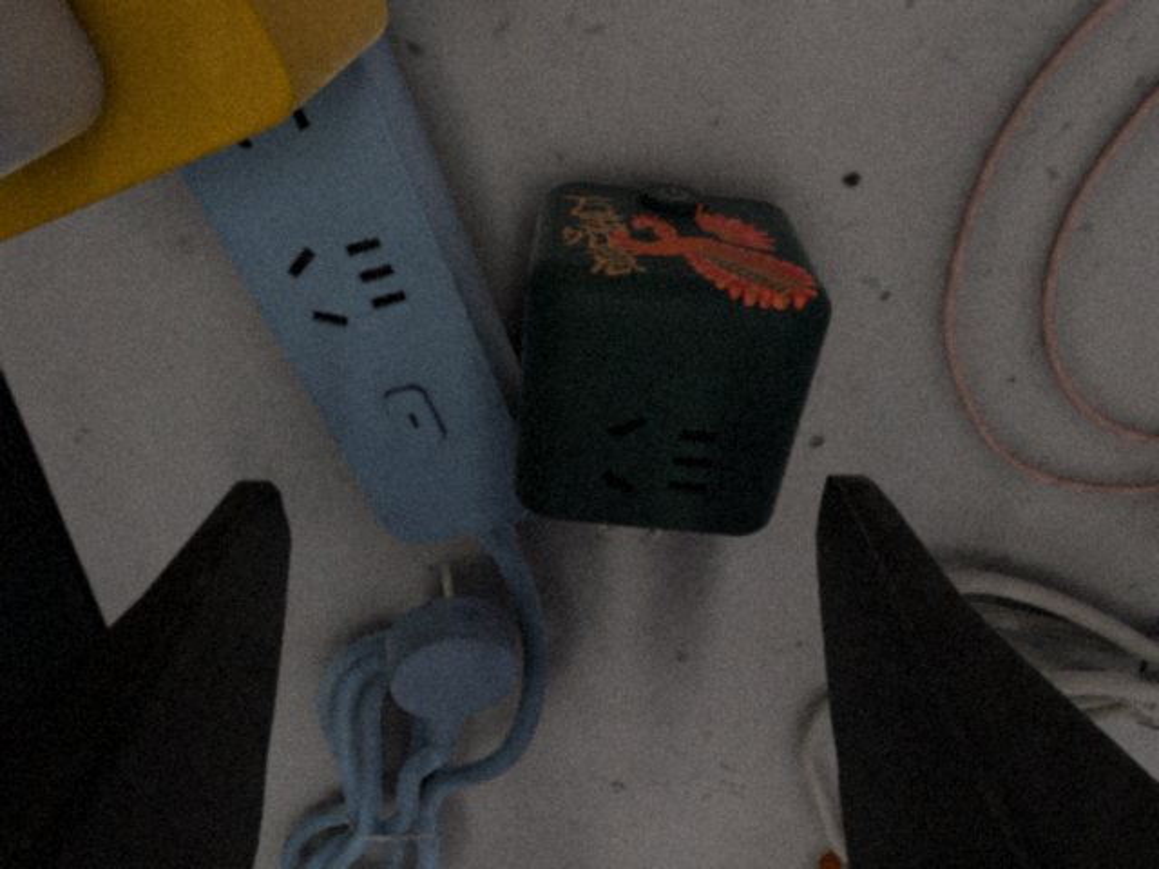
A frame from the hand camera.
Query: What is the longest dimension of the dark green plug adapter at (676,357)?
(A) 3 inches
(B) 2 inches
(C) 1 inch
Result: (A)
Query: Width across the dark green plug adapter at (676,357), please.
(A) 2 inches
(B) 6 inches
(C) 1 inch
(D) 4 inches
Result: (A)
